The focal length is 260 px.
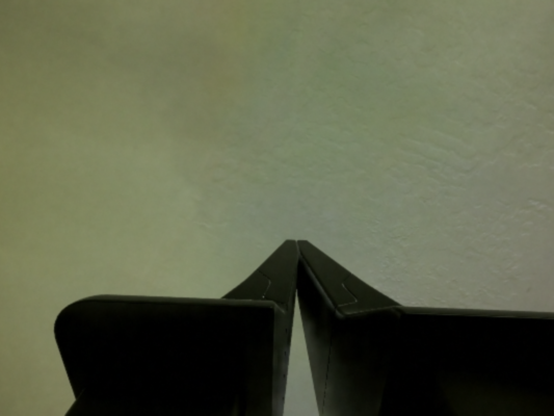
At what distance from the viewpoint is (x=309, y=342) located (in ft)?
0.255

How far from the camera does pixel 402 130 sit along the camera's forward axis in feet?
0.916

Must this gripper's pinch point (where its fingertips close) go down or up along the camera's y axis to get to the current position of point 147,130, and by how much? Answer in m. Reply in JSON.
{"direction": "up", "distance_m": 0.107}

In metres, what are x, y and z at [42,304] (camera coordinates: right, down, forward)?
(-0.283, 0.116, 0.304)

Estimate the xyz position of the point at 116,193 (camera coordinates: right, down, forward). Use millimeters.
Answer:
(-187, -17, 297)

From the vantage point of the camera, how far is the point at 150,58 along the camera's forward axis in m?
0.291

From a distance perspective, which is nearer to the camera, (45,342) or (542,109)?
(542,109)

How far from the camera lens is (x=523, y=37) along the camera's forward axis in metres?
0.271

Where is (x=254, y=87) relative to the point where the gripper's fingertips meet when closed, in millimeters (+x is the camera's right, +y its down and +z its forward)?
(-33, -151, 179)

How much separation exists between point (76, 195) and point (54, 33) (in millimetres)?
190

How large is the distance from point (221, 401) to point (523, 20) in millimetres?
412

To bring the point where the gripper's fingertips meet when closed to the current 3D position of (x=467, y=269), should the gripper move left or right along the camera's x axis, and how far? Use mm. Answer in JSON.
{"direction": "right", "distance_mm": 194}

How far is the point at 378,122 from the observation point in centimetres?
28.0

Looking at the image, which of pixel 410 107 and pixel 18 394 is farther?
pixel 18 394

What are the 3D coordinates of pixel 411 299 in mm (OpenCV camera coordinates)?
(144, 98, 283)

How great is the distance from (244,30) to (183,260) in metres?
0.267

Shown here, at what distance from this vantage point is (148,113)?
293 millimetres

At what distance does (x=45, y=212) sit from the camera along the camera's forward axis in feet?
0.989

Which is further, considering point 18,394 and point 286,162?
point 18,394

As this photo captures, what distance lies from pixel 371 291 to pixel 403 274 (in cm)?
25.5

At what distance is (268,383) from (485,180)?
12.99 inches

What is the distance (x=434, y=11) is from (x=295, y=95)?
0.166 meters

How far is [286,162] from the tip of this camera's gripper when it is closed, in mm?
192

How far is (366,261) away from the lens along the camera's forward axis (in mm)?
285

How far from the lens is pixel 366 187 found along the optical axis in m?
0.283
